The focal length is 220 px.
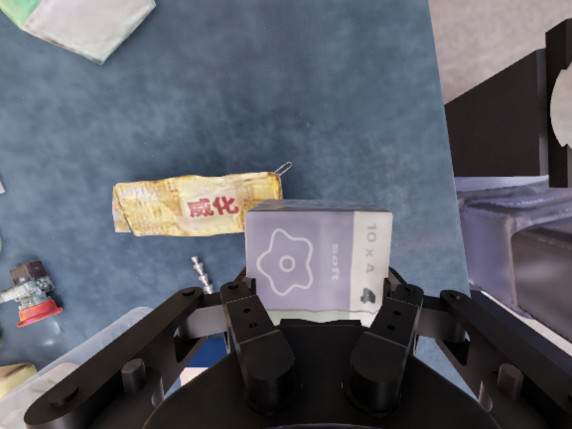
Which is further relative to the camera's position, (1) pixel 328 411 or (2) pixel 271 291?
(2) pixel 271 291

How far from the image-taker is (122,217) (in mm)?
265

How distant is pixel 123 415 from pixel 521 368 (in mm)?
108

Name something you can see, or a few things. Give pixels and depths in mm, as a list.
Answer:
- golden snack package (198, 198): 241 mm

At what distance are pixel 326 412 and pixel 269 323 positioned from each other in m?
0.03

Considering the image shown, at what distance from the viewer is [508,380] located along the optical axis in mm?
52

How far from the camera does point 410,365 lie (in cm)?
5.9

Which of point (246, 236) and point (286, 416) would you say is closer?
point (286, 416)

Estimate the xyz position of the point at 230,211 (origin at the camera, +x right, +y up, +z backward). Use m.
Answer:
(-0.051, 0.003, -0.239)

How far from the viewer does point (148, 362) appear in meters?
0.08

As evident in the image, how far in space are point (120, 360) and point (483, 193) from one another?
597 millimetres

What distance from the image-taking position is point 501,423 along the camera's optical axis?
0.156 ft

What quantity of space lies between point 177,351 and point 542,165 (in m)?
0.39

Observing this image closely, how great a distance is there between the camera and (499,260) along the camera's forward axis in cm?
35.4

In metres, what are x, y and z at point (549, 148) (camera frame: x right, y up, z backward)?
(0.309, 0.077, -0.212)

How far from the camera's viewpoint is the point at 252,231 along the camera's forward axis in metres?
0.12

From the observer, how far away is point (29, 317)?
1.067 ft

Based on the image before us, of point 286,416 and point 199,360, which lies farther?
point 199,360
